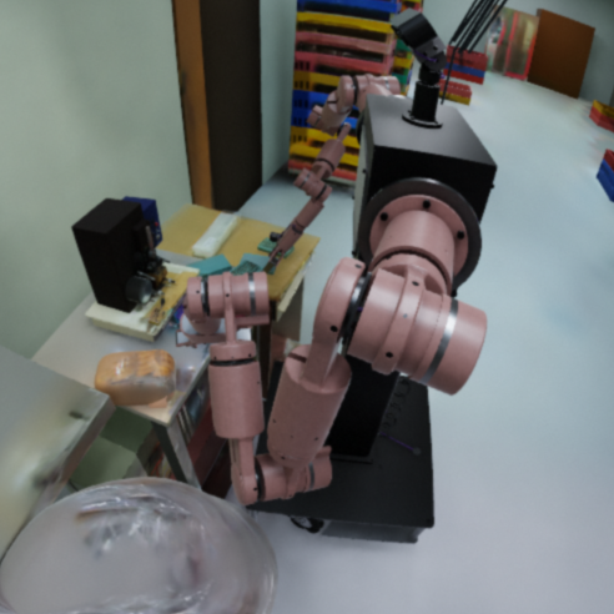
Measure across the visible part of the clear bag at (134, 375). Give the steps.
Physical size ≈ 11.9 cm
Opposite edges: (134, 350), (134, 405)
Size in pixels = 405 − 350 = 55 px
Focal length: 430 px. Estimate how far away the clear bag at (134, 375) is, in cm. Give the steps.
Distance = focal length × physical size / size in pixels = 430 × 11.9 / 55 = 93.0 cm
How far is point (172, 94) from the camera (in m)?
1.761
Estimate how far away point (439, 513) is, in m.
1.471
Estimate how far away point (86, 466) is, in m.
1.106
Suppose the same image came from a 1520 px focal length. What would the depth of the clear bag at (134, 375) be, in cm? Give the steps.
Distance = focal length × physical size / size in pixels = 1520 × 11.9 / 55 = 328.9 cm
